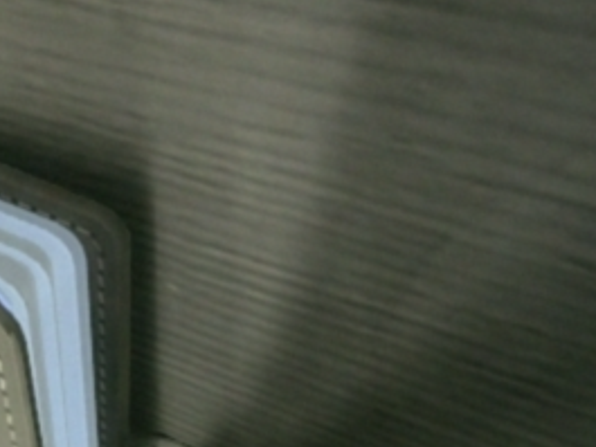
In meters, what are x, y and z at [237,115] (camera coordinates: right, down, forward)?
(-0.007, -0.012, 0.103)

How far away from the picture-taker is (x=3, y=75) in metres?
0.114

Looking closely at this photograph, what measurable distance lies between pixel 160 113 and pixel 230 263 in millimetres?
21

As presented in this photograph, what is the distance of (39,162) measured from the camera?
0.121 meters

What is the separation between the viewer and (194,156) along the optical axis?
0.109m

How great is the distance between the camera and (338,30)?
3.64 inches

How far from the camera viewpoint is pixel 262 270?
0.377ft

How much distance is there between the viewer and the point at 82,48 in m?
0.107

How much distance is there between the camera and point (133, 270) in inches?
4.92

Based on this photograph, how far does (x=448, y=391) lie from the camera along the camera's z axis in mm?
113

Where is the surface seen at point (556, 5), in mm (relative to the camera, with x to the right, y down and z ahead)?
(21, -18, 83)

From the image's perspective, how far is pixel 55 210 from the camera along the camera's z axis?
120mm

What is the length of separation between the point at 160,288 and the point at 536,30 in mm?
60

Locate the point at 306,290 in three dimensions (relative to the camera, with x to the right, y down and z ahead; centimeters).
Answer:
(0.1, 0.8, 11.4)
